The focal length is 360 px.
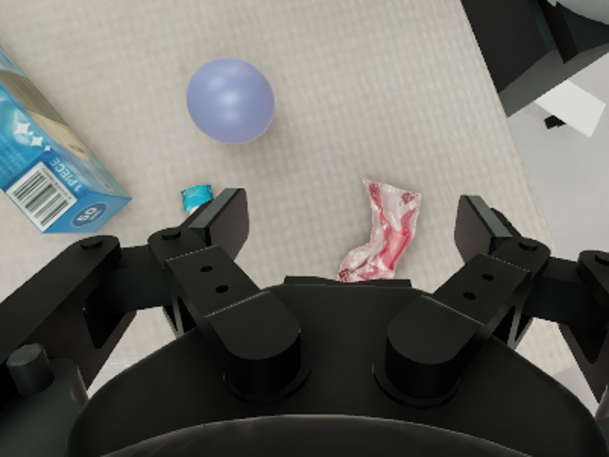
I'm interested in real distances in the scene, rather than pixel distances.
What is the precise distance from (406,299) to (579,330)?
55 millimetres

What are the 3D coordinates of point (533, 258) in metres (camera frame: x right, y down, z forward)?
(0.061, 0.008, 0.090)

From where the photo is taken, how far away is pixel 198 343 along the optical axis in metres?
0.073

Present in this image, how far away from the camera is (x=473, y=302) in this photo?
69 millimetres

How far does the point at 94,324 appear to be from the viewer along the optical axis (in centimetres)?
10.9

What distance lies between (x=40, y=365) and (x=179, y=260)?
0.094 ft

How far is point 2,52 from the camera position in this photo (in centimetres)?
31.9

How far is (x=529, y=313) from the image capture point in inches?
3.84

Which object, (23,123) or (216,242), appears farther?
(23,123)

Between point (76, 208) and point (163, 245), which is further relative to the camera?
point (76, 208)

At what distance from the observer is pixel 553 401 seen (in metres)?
0.056

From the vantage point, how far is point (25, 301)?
0.284 ft

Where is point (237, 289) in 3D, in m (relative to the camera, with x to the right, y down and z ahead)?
(-0.013, 0.012, 0.077)

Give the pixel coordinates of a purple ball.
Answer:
(230, 102)

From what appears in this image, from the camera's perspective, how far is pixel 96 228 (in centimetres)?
31.5

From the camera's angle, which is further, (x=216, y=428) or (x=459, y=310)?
(x=459, y=310)

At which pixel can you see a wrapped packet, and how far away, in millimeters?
(377, 261), 286 millimeters

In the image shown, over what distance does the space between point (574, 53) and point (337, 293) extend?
34.3 centimetres

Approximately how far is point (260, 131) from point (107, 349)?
0.204 m
